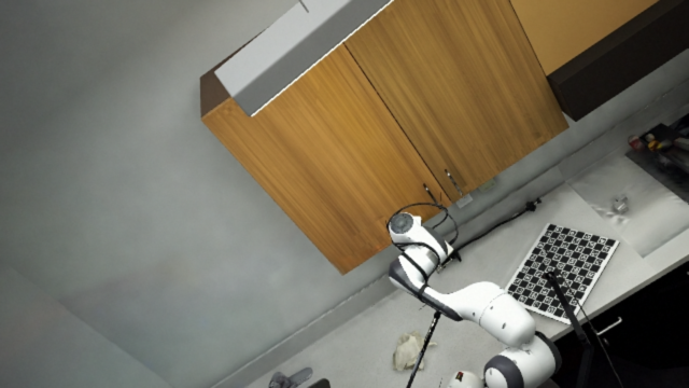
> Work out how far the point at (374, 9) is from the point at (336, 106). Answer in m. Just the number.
0.80
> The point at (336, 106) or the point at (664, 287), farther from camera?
point at (664, 287)
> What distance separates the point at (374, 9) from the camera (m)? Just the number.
1.06
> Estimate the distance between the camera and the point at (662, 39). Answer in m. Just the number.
1.89
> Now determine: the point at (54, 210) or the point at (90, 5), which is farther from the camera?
point at (54, 210)
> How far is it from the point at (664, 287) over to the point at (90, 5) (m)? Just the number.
2.10
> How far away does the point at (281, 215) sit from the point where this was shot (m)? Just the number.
2.43
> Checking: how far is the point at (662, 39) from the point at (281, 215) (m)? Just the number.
1.43
